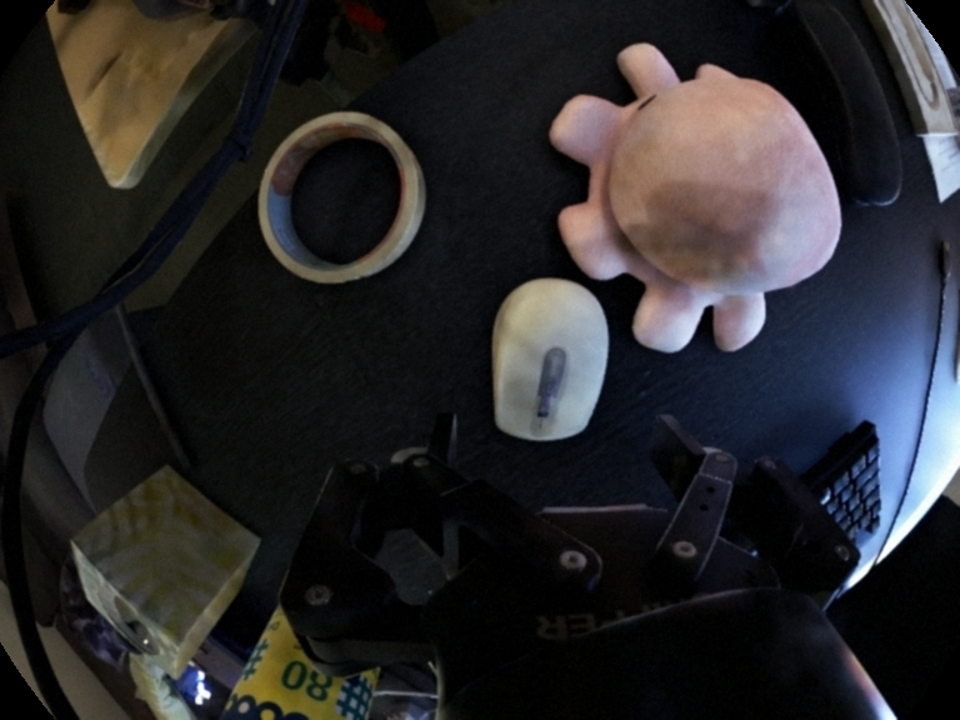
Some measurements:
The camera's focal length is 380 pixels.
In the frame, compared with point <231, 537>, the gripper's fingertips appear higher.
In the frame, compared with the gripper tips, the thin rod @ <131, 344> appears higher.
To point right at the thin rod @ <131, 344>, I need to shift 32cm left and 3cm up.
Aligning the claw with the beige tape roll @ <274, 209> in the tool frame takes 15cm left and 10cm up.
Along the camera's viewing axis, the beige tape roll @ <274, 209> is 18cm out.
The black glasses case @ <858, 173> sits 27cm from the gripper's fingertips.
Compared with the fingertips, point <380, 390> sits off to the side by 10cm left.
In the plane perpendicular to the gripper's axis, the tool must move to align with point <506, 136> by 2cm left and 14cm up.
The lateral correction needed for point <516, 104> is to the left.
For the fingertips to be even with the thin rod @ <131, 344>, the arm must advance 5cm.
